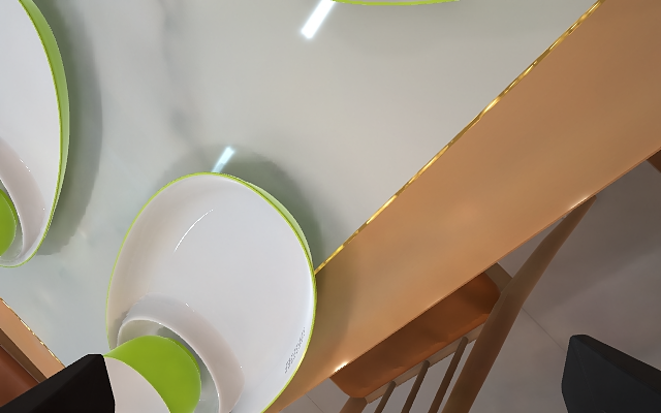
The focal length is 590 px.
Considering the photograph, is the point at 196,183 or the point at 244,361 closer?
the point at 196,183

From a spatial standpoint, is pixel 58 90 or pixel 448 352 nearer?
pixel 58 90

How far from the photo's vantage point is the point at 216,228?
50.3 centimetres

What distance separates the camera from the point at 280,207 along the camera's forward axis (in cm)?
43.1

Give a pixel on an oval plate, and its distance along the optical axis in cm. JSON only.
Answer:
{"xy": [246, 260], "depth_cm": 50.2}

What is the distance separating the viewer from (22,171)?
0.614 meters

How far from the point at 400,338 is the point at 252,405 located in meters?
0.365

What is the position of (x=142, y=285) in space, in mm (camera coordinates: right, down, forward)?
(-190, 80, 596)

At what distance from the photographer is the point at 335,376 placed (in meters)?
1.006

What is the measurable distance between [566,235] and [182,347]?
641 mm

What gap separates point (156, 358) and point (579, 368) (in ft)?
1.709

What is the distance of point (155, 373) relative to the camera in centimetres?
55.8

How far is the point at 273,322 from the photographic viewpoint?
522mm

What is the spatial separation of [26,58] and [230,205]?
23.9 cm

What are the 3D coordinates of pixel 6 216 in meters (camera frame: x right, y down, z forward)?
(-0.352, 0.011, 0.643)

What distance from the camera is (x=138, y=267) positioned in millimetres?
575

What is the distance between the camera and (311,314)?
45.2 cm

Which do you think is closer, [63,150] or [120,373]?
[63,150]
